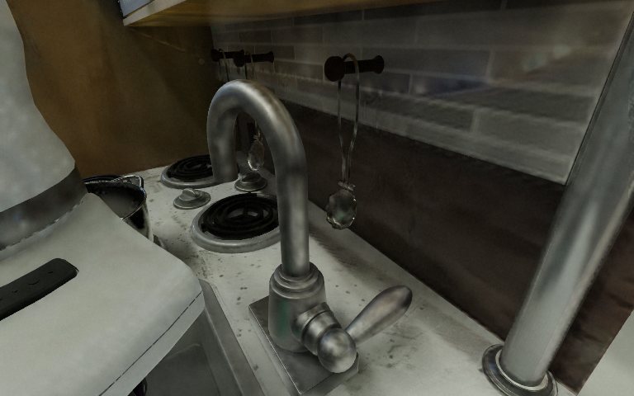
When the hanging ladle at (345, 200) and the faucet at (294, 222) are compared by distance to the camera, the closer is the faucet.
In this photo, of the stove knob at (187, 195) and the tap lever at (336, 353), the one closer to the camera is the tap lever.
The distance from the camera to pixel (281, 297) is 20 cm.
Measured from the camera, the closer of pixel (436, 295) and pixel (617, 200) is pixel (617, 200).
From the camera's viewpoint, the farther of pixel (437, 340) and pixel (11, 232) is pixel (437, 340).
When pixel (137, 342) and pixel (390, 367) are compared by camera distance, the farther is pixel (390, 367).
Pixel (11, 232) and the tap lever at (336, 353) are 16 cm apart.
